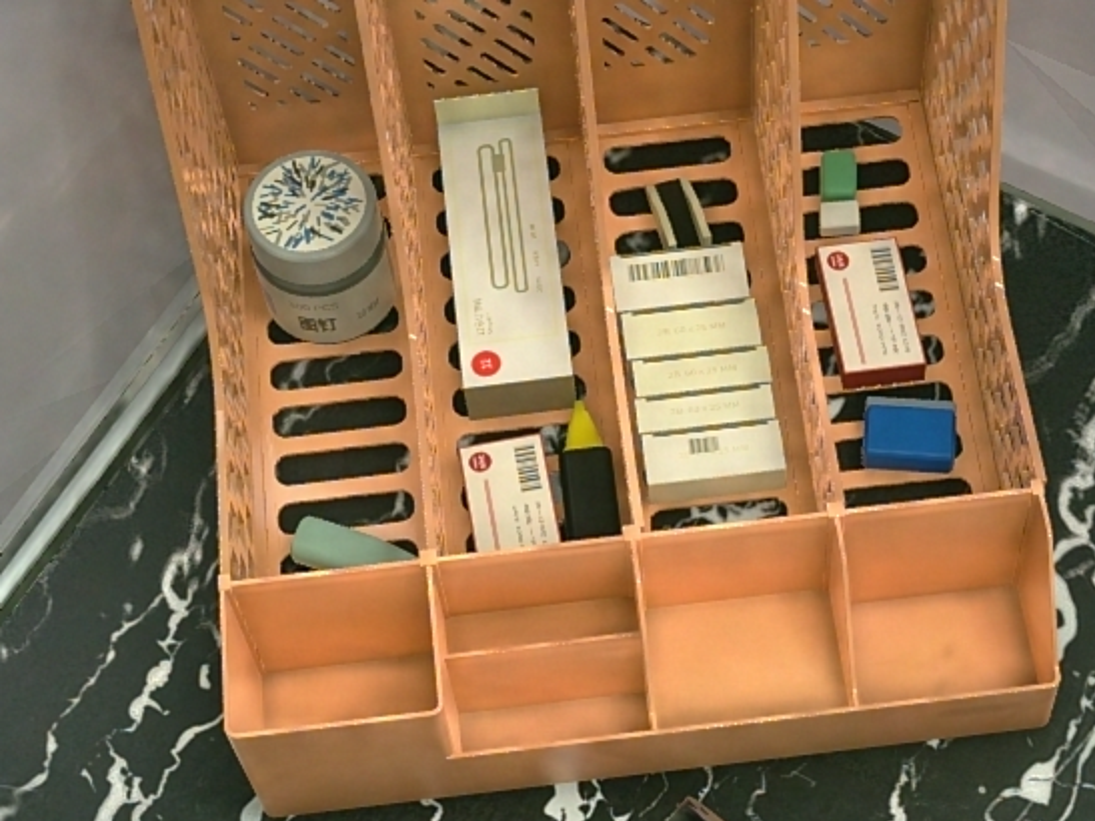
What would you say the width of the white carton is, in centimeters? 4.8 centimeters
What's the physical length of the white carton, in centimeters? 15.1 centimeters
